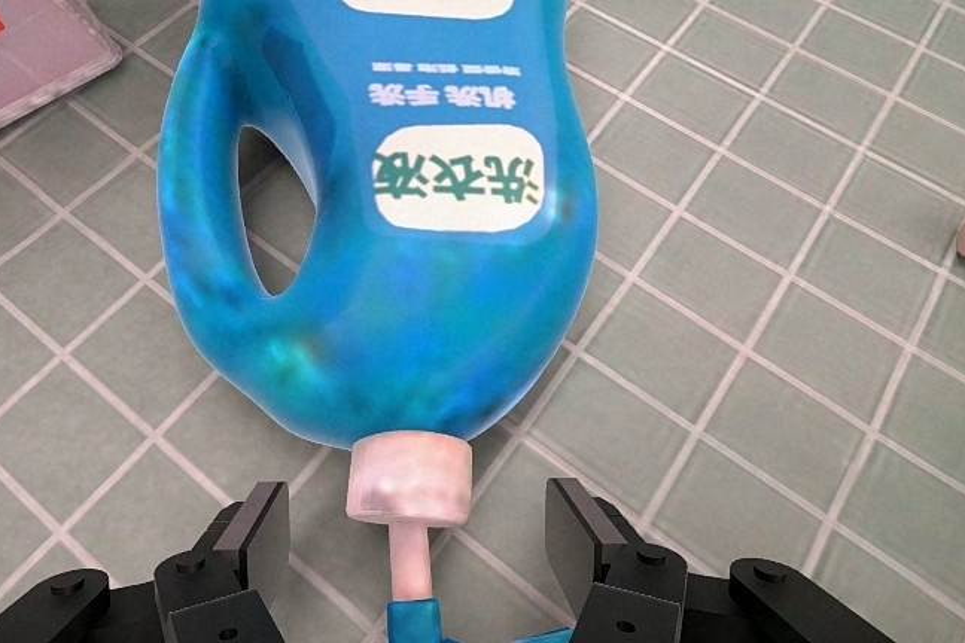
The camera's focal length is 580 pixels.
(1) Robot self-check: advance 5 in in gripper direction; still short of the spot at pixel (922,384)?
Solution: No.
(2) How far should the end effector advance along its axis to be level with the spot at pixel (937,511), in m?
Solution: About 0.034 m.
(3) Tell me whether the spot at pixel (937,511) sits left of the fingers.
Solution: No.
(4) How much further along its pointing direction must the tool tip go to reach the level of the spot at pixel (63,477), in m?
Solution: About 0.040 m.
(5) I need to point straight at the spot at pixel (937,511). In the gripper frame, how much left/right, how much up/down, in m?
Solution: Right: 0.169 m, then down: 0.016 m.
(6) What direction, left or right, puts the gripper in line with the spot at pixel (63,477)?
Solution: Left.
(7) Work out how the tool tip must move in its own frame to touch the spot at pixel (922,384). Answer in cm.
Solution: Right: 18.0 cm, then up: 2.1 cm, then forward: 5.6 cm.
